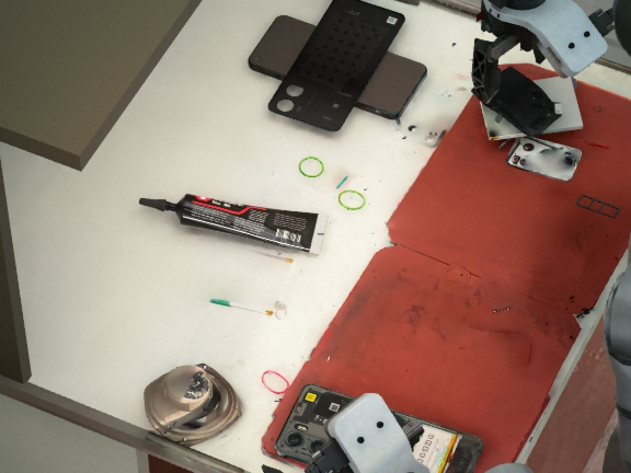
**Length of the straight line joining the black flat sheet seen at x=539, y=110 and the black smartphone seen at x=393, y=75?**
0.15m

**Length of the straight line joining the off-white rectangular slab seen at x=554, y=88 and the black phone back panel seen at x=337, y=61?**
0.21m

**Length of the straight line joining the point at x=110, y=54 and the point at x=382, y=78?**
0.55m

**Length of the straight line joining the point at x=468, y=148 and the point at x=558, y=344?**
0.24m

